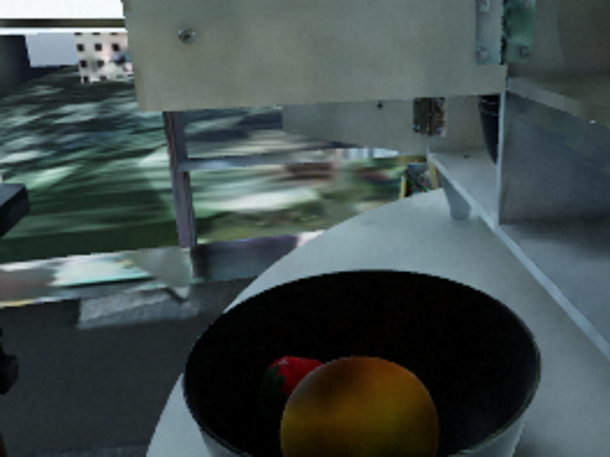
what is the distance from camera to point [369, 10] minus the distance to point [434, 441]
Use inches.
Answer:
3.4
what is the distance from camera to point [309, 93] minus the distance to point [379, 451]
Use inches.
Answer:
4.7
Estimate the distance from the camera to point [260, 45]. Use inches.
Answer:
13.9
what depth is point [485, 84] at
Use inches.
Answer:
14.4
Checking: how far is point [576, 52] from my camera right now? Use inches.
Answer:
14.4
